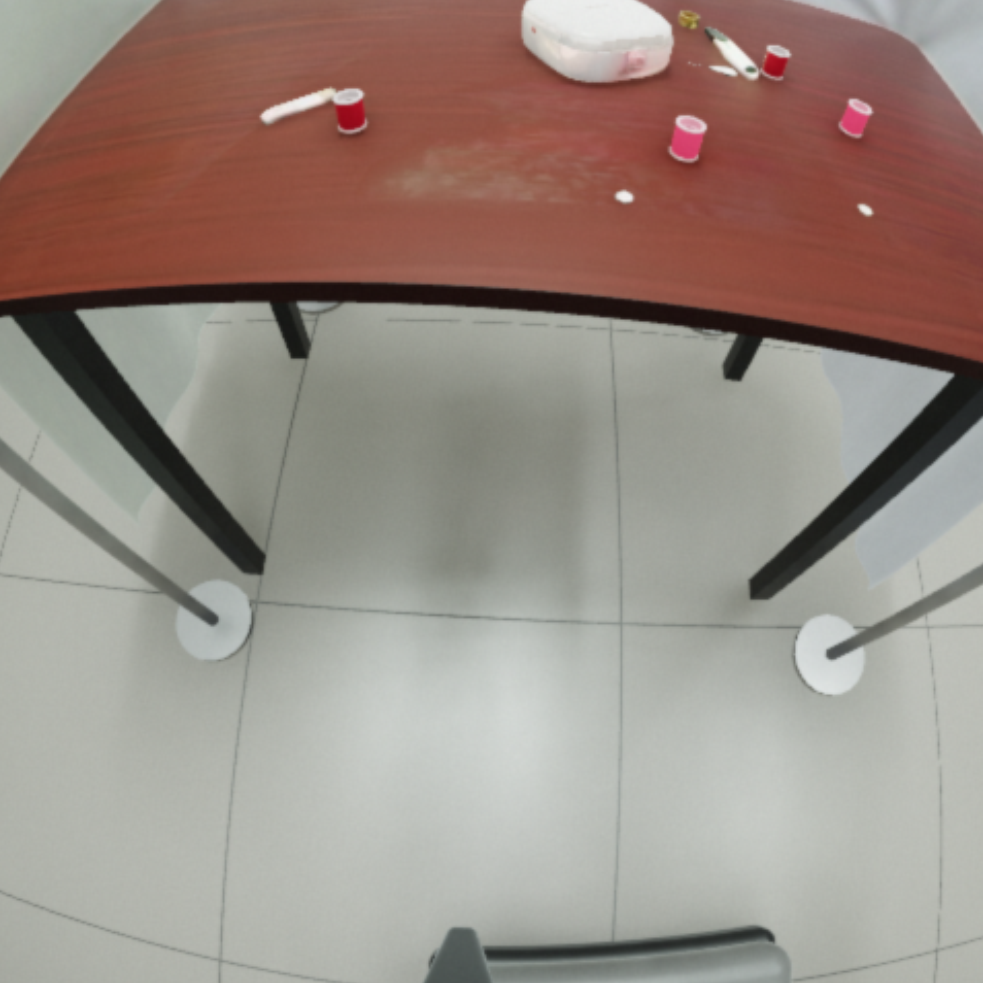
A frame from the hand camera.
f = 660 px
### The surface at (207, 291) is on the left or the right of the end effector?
Left

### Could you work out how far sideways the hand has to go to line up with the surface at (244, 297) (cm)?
14.9 centimeters to the left

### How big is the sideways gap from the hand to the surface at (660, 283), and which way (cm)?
10.6 centimeters to the right

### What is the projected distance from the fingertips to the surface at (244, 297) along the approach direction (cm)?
~32.6 centimeters

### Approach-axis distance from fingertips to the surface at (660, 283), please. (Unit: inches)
~12.3 inches

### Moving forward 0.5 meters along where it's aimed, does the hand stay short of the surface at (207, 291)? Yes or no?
No

